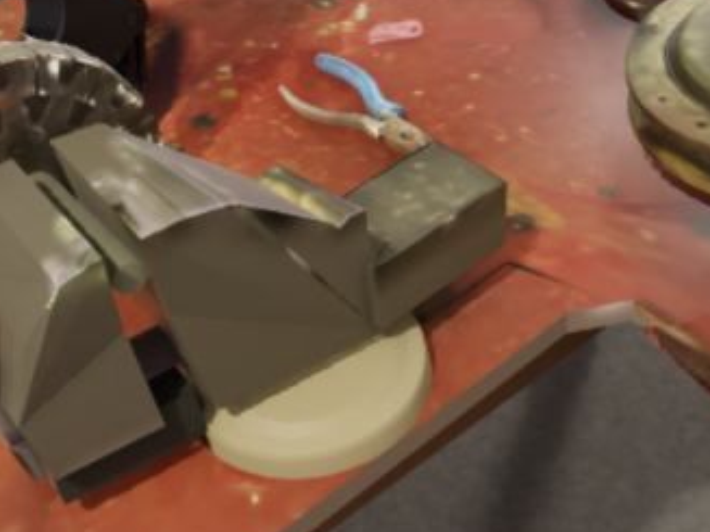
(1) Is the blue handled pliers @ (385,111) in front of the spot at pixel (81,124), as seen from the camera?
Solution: No
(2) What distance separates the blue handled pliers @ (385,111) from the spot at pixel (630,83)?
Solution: About 17.3 cm
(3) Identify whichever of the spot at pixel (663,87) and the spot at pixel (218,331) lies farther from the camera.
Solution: The spot at pixel (663,87)
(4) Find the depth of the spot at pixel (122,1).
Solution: About 61.6 cm
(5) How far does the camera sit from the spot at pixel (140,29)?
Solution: About 63.3 cm
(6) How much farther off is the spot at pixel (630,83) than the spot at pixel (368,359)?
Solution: About 9.9 cm
